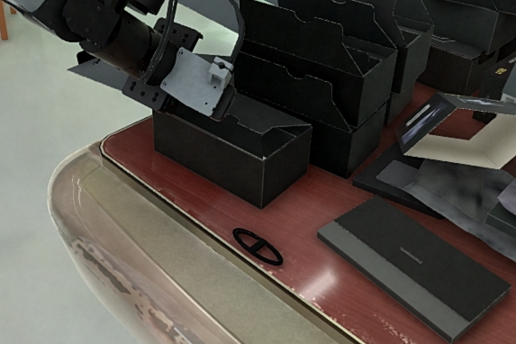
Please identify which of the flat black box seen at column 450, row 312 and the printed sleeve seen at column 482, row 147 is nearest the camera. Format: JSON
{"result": "flat black box"}

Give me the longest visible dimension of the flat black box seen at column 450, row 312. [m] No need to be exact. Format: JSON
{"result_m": 0.17}

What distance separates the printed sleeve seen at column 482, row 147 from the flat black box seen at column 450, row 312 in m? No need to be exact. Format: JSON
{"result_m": 0.26}

